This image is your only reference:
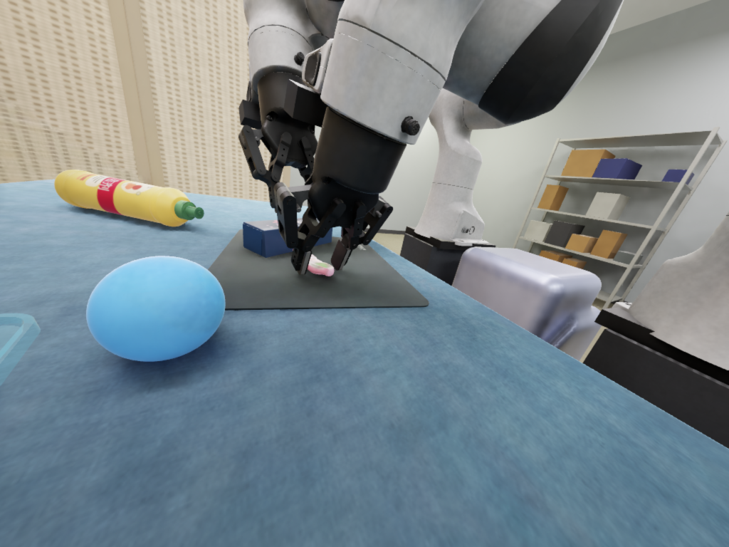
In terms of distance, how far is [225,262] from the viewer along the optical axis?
0.939 feet

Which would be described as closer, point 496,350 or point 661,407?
point 496,350

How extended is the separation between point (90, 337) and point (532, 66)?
1.190 feet

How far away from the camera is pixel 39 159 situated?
66.6cm

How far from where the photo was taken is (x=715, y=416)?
0.226 meters

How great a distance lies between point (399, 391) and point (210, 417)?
4.17 inches

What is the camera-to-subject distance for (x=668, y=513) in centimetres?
11.0

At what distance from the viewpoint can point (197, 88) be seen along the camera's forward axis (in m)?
0.811

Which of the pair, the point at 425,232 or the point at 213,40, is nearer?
the point at 425,232

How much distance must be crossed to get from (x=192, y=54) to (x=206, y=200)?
0.545m

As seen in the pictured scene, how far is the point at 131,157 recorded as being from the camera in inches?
30.59

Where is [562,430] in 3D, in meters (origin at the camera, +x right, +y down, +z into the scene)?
(0.123, 0.097, 0.143)

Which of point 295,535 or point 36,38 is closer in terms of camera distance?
point 295,535

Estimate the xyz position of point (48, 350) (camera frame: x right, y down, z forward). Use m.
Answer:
(-0.186, 0.045, 0.135)

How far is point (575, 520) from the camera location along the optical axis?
3.99 inches

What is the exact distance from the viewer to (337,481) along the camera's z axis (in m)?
0.100

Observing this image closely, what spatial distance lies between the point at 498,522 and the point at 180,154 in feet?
3.877

